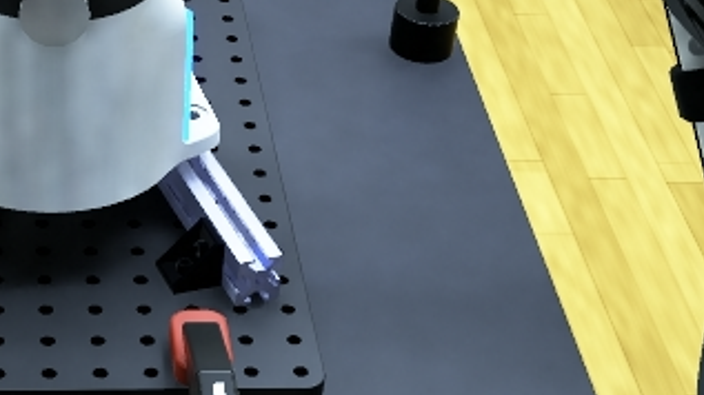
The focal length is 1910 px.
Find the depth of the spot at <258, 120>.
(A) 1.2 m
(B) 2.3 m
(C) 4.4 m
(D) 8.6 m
(A)
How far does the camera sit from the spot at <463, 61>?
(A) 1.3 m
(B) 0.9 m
(A)
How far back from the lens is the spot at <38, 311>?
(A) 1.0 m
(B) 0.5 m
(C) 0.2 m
(A)
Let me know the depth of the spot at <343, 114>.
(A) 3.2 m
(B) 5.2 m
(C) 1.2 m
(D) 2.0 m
(C)
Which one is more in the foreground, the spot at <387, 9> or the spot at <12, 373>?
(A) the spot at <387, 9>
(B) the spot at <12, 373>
(B)
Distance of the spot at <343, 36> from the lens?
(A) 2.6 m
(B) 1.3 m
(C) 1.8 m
(B)
